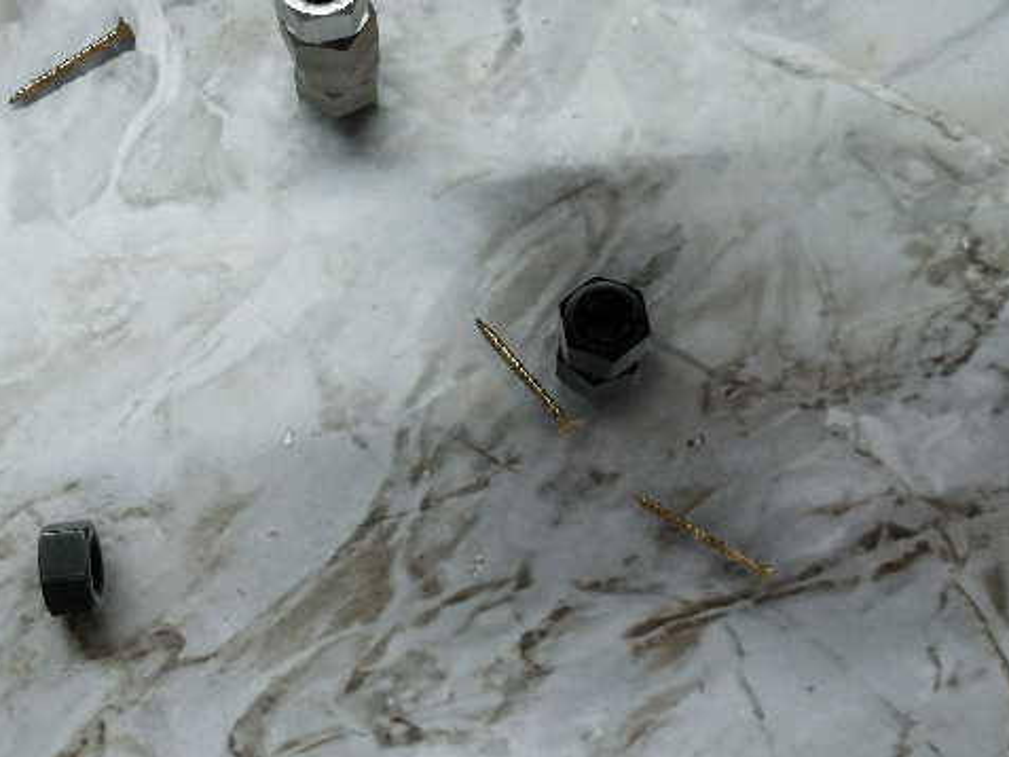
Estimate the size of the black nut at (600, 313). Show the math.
True span ~ 2.5 cm
Endpoints: (593, 277), (613, 375)
Span in pixels = sqrt((613 - 593)**2 + (375 - 277)**2) = 100 px
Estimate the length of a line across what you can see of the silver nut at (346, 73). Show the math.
True span ~ 2.0 cm
Endpoints: (305, 86), (378, 63)
Span in pixels = sqrt((378 - 305)**2 + (86 - 63)**2) = 77 px
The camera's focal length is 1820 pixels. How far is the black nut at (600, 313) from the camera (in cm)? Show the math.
Depth = focal length * true span / span in pixels = 1820 * 2.5 / 100 = 45.5 cm
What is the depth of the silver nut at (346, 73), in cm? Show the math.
Depth = focal length * true span / span in pixels = 1820 * 2.0 / 77 = 47.3 cm
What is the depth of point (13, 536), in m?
0.452
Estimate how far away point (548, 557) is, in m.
0.448
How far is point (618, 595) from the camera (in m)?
0.445
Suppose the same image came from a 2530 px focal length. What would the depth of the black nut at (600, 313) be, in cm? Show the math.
Depth = focal length * true span / span in pixels = 2530 * 2.5 / 100 = 63.2 cm
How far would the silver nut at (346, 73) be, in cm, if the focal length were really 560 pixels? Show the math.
Depth = focal length * true span / span in pixels = 560 * 2.0 / 77 = 14.5 cm
